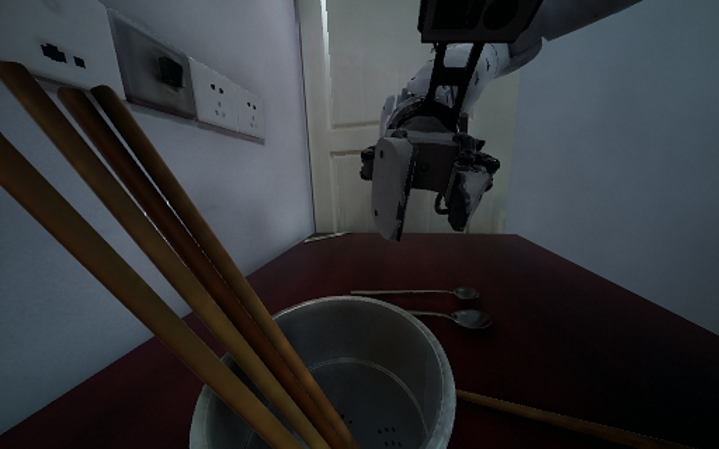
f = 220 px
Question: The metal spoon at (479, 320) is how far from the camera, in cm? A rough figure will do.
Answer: 26

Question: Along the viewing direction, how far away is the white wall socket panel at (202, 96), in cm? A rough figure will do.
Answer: 33

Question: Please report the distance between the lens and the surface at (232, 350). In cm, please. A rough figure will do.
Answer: 8

